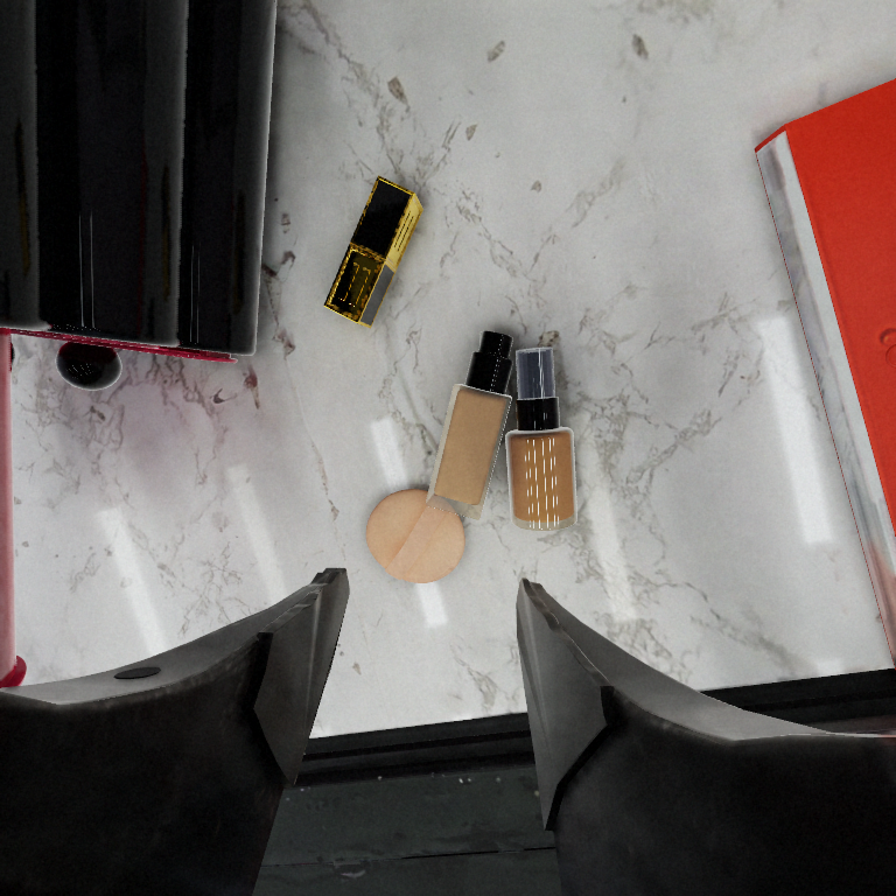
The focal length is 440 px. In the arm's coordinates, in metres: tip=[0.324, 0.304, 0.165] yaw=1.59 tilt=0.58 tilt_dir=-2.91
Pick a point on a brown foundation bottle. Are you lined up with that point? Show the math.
Brown foundation bottle: at (544, 509)
Spot straight below the gripper: (466, 491)
Error right in the image ≈ 0.042 m
Error up in the image ≈ -0.006 m
Image right, in the arm's axes = (cos(yaw), sin(yaw)) = (cos(1.59), sin(1.59)) = (-0.019, 1.000)
Image up, in the arm's axes = (-sin(yaw), cos(yaw)) = (-1.000, -0.019)
Move = error right × image right + error up × image up = 0.042 × (-0.019, 1.000) + (-0.006) × (-1.000, -0.019) = (0.005, 0.042) m
Goal = tip + move = (0.324, 0.304) + (0.005, 0.042) = (0.329, 0.346) m
Distance to move = √(0.005² + 0.042²) = 0.042 m
Lined up (within 0.02 m)? 0.042 ≥ 0.02, so no
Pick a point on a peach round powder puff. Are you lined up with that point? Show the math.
Peach round powder puff: at (421, 554)
Spot straight below the gripper: (466, 491)
Error right in the image ≈ -0.029 m
Error up in the image ≈ -0.048 m
Image right, in the arm's axes = (cos(yaw), sin(yaw)) = (cos(1.59), sin(1.59)) = (-0.019, 1.000)
Image up, in the arm's axes = (-sin(yaw), cos(yaw)) = (-1.000, -0.019)
Move = error right × image right + error up × image up = -0.029 × (-0.019, 1.000) + (-0.048) × (-1.000, -0.019) = (0.049, -0.028) m
Goal = tip + move = (0.324, 0.304) + (0.049, -0.028) = (0.373, 0.276) m
Distance to move = √(0.049² + (-0.028)²) = 0.056 m
Lined up (within 0.02 m)? 0.056 ≥ 0.02, so no
